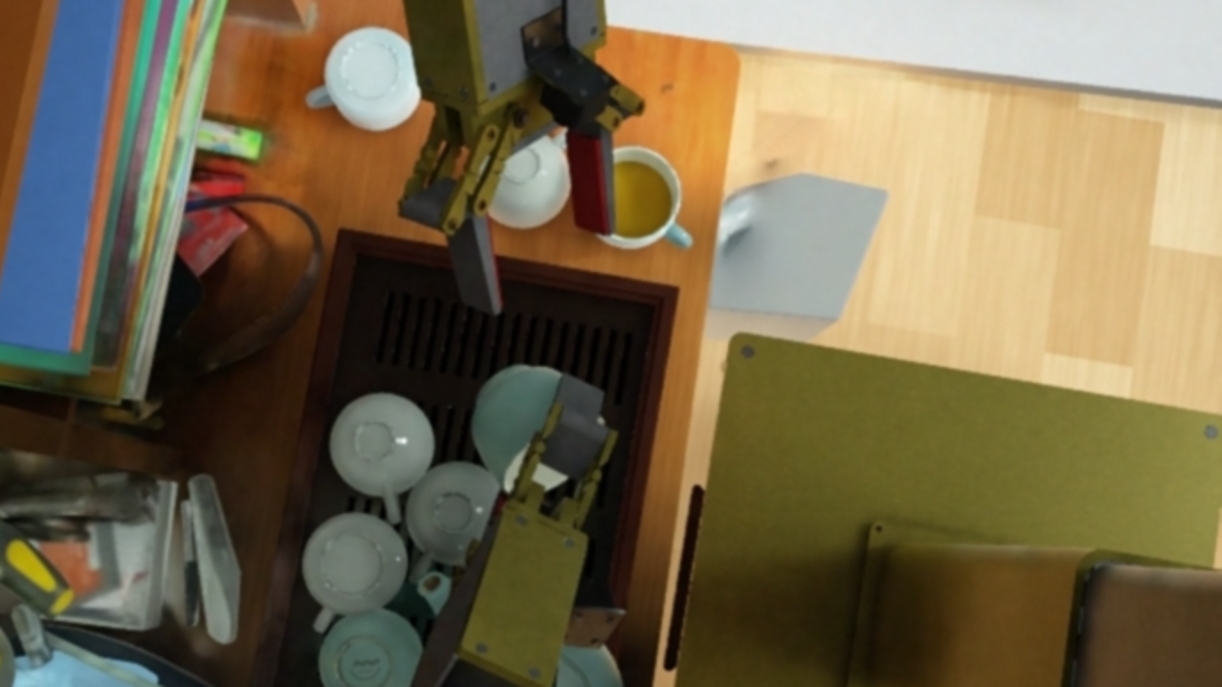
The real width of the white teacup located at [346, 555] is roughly 63 mm.
